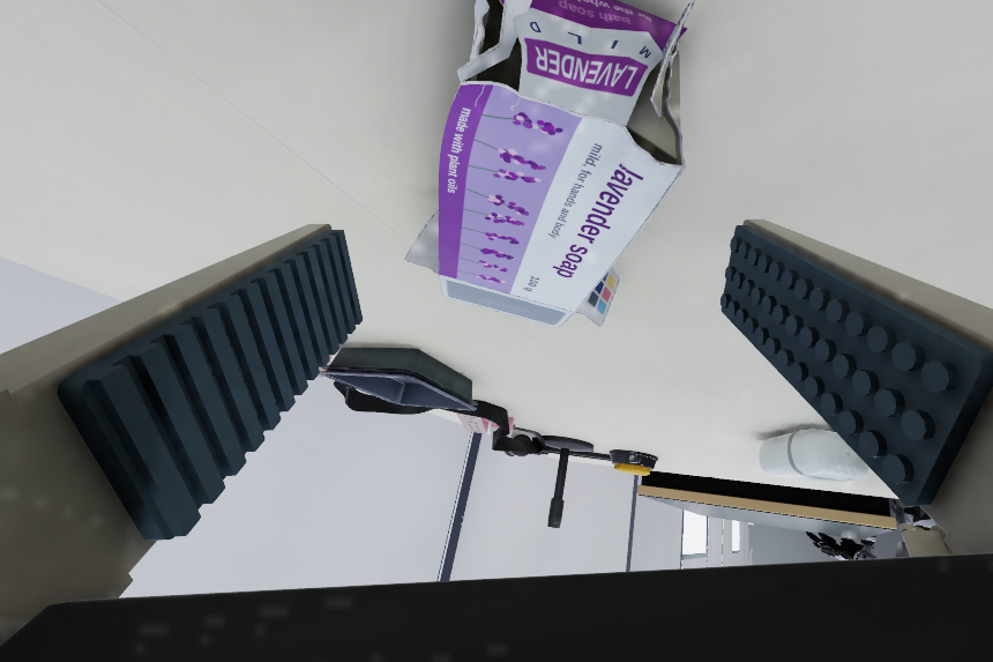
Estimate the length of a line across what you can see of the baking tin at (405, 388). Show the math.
True size ≈ 12.9 cm
Edge pixels: (326, 377), (460, 396)
Size in pixels = √((460 − 326)² + (396 − 377)²) = 135 px
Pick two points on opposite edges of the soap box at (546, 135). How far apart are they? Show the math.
True size ≈ 5.1 cm
Edge pixels: (449, 113), (685, 167)
Size in pixels = √((685 − 449)² + (167 − 113)²) = 242 px
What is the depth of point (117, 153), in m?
0.191
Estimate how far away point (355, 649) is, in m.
0.017
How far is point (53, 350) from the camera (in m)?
0.039
